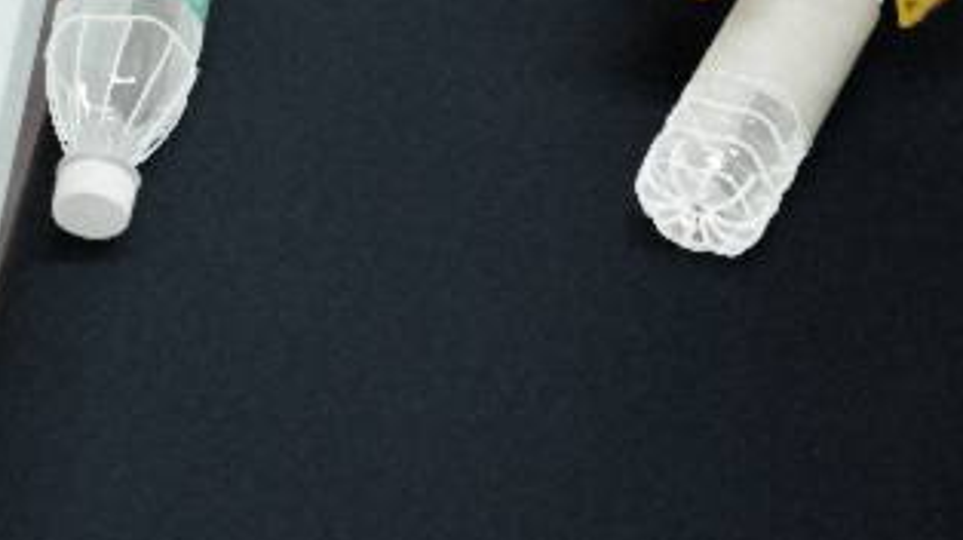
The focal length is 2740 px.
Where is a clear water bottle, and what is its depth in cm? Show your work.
Location: (762, 50)
Opposite edges: (727, 21), (839, 88)
Apparent size = √((839 − 727)² + (88 − 21)²) = 131 px
Actual size ≈ 5.3 cm
Distance = focal length × actual size ÷ apparent size = 2740 × 5.3 ÷ 131 = 110.9 cm
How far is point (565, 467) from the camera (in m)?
1.021
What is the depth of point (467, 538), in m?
1.003
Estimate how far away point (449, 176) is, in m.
1.118
